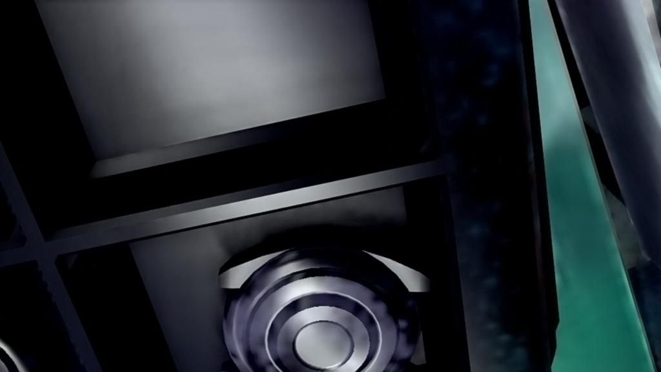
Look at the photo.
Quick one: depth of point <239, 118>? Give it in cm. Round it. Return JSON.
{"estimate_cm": 13}
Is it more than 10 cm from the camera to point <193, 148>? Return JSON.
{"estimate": true}
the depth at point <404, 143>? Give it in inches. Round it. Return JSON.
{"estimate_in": 5}
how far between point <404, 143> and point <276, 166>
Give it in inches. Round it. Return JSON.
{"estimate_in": 1}
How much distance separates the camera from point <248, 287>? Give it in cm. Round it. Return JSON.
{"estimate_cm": 13}
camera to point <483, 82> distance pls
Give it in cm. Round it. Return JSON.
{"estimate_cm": 11}
